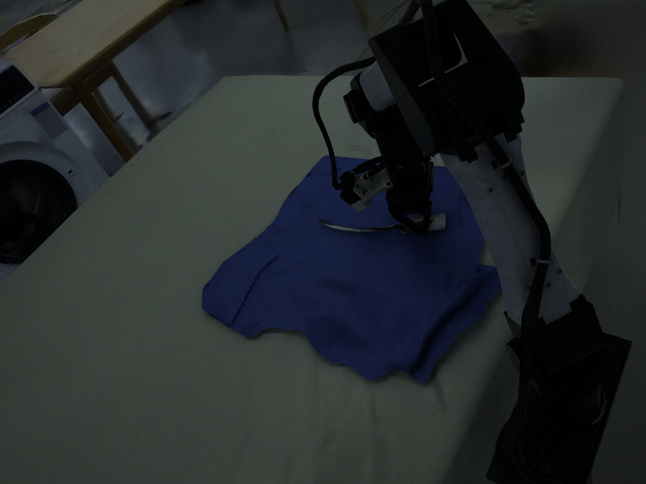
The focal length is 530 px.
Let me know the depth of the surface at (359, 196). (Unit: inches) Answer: approx. 33.1 inches
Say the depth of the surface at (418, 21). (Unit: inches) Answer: approx. 19.7 inches
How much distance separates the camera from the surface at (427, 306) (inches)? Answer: approx. 29.7 inches
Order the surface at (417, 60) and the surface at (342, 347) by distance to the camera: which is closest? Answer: the surface at (417, 60)
